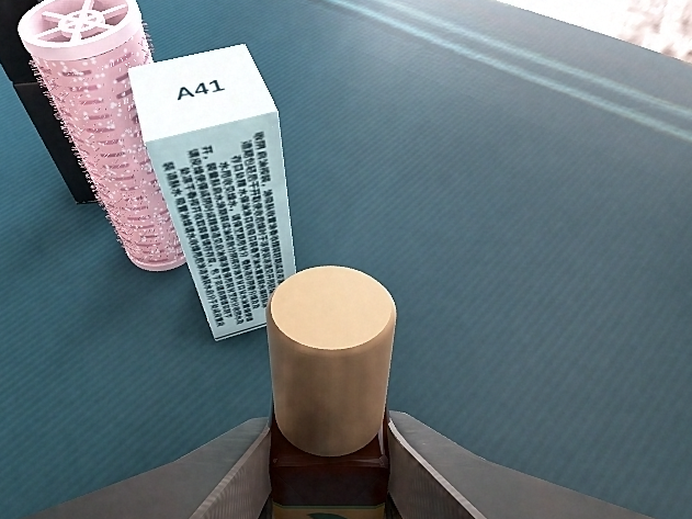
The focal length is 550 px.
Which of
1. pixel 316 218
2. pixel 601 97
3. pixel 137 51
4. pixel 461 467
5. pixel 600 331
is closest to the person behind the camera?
pixel 461 467

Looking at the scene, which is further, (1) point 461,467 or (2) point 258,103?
(2) point 258,103

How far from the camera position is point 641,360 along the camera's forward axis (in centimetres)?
13.8

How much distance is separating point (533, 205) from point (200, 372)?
4.32 inches

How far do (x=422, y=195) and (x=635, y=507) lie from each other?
99 mm

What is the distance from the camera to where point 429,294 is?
151mm

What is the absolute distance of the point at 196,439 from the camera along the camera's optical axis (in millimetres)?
127

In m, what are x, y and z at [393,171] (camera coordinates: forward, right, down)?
(0.181, 0.015, -0.029)

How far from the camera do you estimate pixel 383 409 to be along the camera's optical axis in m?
0.08

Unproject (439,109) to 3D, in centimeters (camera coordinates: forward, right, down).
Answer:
(20.0, 3.4, -5.4)

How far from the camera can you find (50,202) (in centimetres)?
17.5

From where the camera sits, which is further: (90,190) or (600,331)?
(90,190)

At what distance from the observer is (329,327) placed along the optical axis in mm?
68

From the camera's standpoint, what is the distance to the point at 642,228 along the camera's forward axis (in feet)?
0.54

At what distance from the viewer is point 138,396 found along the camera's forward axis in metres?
0.13

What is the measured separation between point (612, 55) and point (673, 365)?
0.445ft

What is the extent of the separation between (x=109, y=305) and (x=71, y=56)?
0.231 ft
